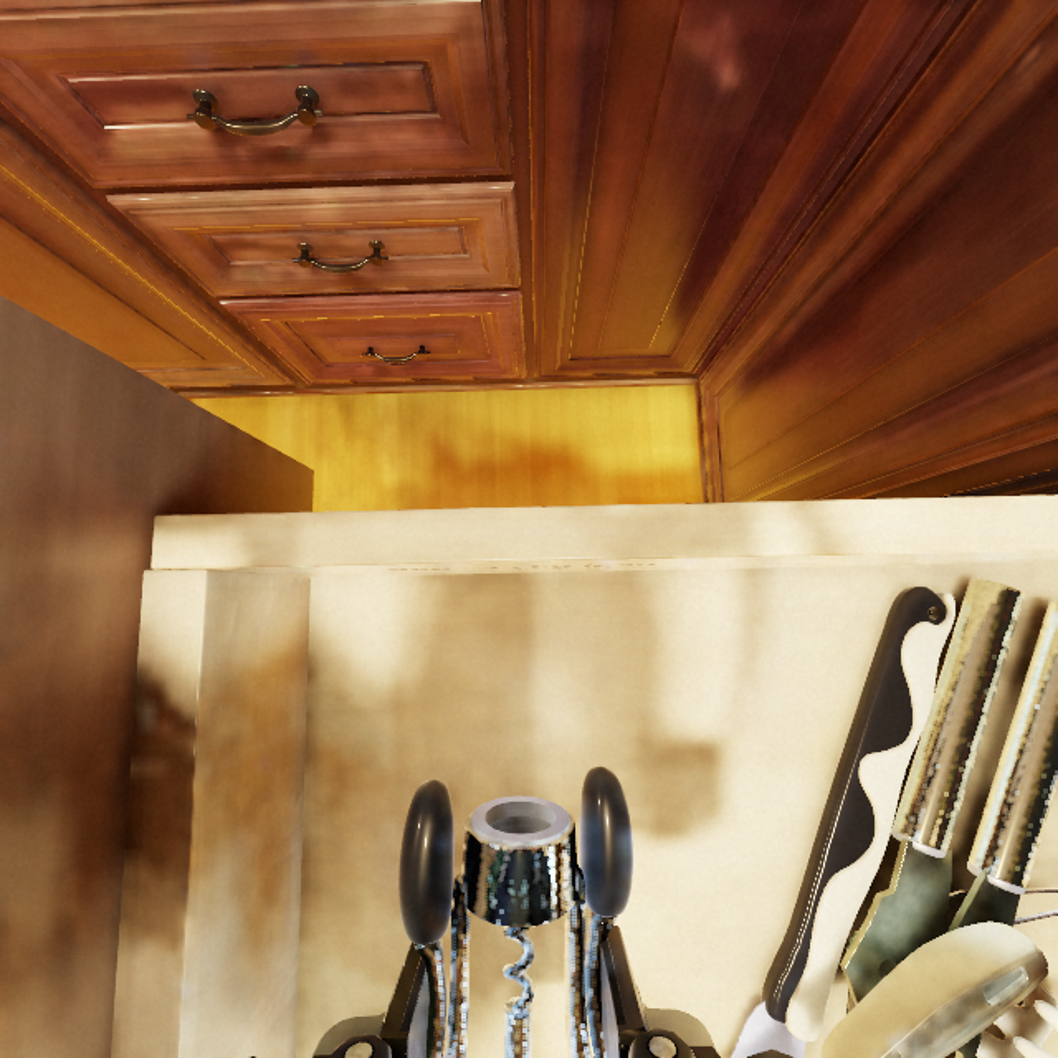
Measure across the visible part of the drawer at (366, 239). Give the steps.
Physical span ≈ 36.6 cm
Edges: (158, 246), (517, 234)
Span in pixels = √((517 − 158)² + (246 − 234)²) = 359 px
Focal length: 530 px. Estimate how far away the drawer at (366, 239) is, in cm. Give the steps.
Depth = focal length × physical span ÷ span in pixels = 530 × 36.6 ÷ 359 = 54.0 cm
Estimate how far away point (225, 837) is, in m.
0.153
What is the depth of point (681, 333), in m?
0.764
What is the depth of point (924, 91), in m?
0.364
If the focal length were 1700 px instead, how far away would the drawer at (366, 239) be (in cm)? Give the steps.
Depth = focal length × physical span ÷ span in pixels = 1700 × 36.6 ÷ 359 = 173.3 cm
